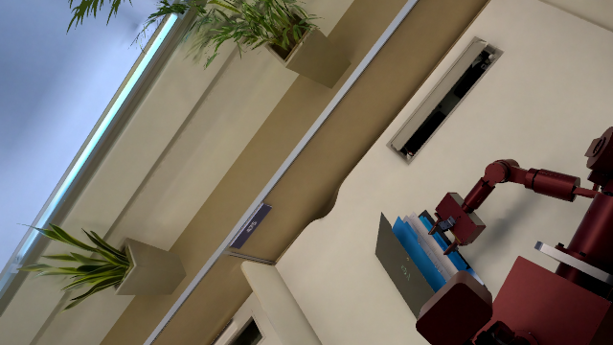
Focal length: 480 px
Question: I'd like the distance from the camera to the spot at (397,315). Measure in cm.
Answer: 160 cm

Question: how far away is the cable grommet lid at (470,53) from the camera in this shot
Measure in cm.
Answer: 168 cm

Question: What is the distance between the camera and the cable hatch at (472,81)? Measure in cm.
Answer: 177 cm

Question: Which has the lower depth value, the spot at (290,132) or the grey folder at (400,266)?
Answer: The grey folder at (400,266)

Question: The spot at (521,122) — depth? Measure in cm.
Answer: 152 cm

Question: Could you estimate how far the spot at (318,34) is from the camera? Measure in cm.
Answer: 283 cm

Question: which of the spot at (565,69) and the spot at (364,172) does the camera see from farther away
Answer: The spot at (364,172)

